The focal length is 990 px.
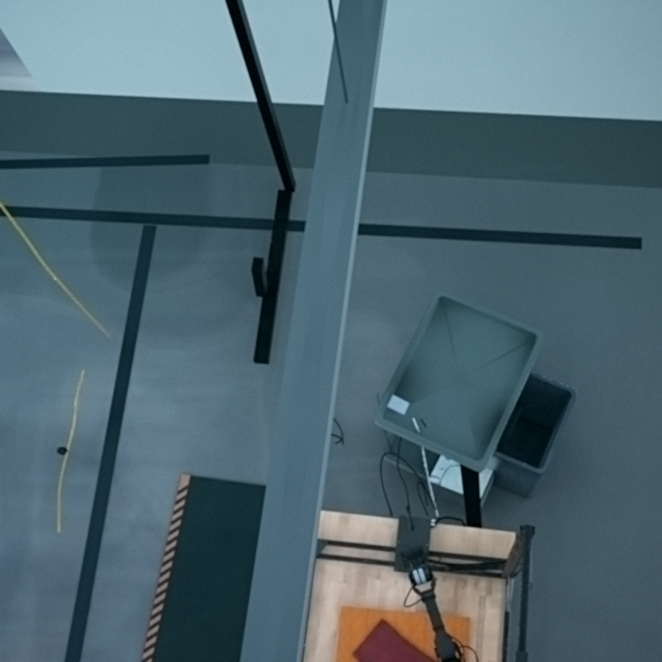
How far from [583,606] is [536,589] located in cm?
21.2

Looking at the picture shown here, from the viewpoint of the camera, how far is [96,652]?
4.52m

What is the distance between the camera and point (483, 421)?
390.2cm

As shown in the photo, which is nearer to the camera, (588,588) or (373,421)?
(588,588)

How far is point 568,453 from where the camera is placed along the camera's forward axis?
4.60 meters

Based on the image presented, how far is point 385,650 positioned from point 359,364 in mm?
1620

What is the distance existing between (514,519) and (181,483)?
62.04 inches

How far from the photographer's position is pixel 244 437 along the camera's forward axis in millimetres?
4803

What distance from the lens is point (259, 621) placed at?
5.804 ft

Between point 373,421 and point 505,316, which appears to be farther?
point 373,421

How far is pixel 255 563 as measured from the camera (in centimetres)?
180.7

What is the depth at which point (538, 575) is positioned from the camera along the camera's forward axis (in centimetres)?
442.5

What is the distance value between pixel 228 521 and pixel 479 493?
133.9 centimetres

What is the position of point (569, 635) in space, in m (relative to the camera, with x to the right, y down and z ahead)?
(1.041, 1.330, 4.321)

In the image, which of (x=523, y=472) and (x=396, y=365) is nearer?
(x=523, y=472)

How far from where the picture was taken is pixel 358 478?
183.88 inches

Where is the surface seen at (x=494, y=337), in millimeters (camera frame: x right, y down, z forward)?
(662, 28, 4019)

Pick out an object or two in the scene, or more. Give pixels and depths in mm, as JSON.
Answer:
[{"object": "board", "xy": [422, 639], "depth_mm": 3596}]
